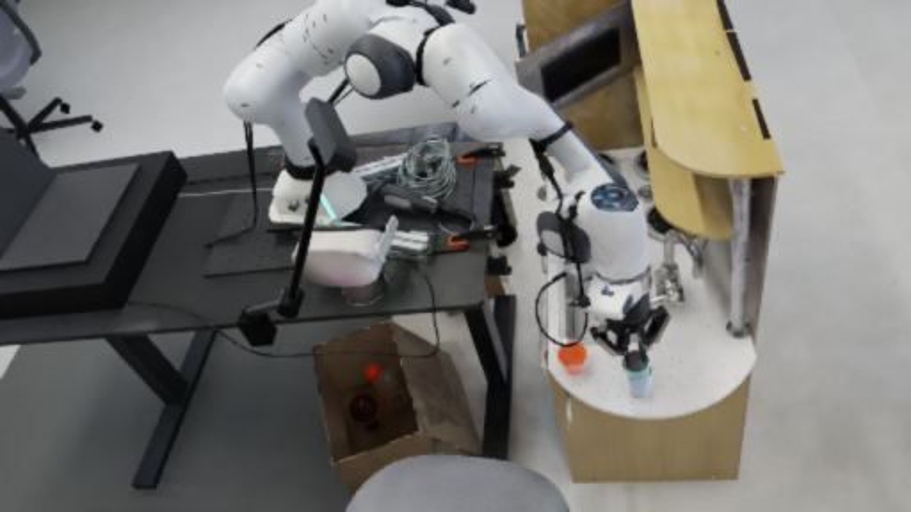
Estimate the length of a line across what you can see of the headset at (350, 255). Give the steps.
Real size ≈ 11.5 cm
Edge pixels: (349, 225), (352, 285)
Size in pixels = √((352 - 349)² + (285 - 225)²) = 60 px
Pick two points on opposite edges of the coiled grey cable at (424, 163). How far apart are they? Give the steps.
Real size ≈ 11.4 cm
Edge pixels: (407, 156), (453, 174)
Size in pixels = √((453 - 407)² + (174 - 156)²) = 49 px
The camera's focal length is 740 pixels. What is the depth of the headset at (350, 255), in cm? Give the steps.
Distance = focal length × real size / size in pixels = 740 × 11.5 / 60 = 141.8 cm
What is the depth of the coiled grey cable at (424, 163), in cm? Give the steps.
Distance = focal length × real size / size in pixels = 740 × 11.4 / 49 = 172.2 cm
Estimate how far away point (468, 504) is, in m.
1.38
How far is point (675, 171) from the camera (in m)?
1.39
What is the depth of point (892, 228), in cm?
220.1
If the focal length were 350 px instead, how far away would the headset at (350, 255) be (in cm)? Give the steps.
Distance = focal length × real size / size in pixels = 350 × 11.5 / 60 = 67.1 cm
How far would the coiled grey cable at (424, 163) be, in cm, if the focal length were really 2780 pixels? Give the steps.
Distance = focal length × real size / size in pixels = 2780 × 11.4 / 49 = 646.8 cm
